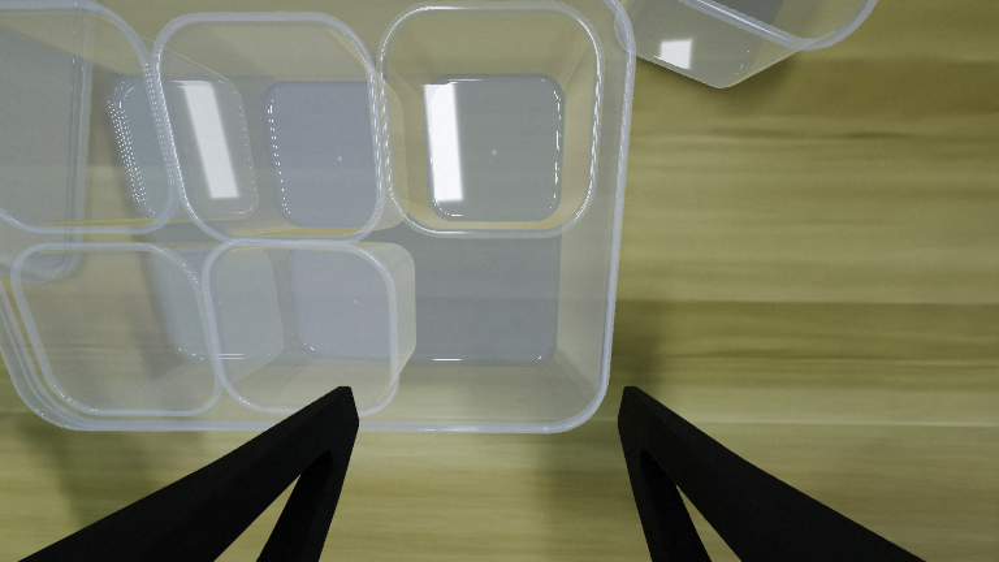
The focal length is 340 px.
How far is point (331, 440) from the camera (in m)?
0.08
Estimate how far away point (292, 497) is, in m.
0.07
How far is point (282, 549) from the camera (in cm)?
6.8
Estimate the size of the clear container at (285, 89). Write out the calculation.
Physical span ≈ 8.9 cm
Opposite edges: (166, 146), (379, 109)
Span in the image = √((379 − 166)² + (146 − 109)²) = 216 px
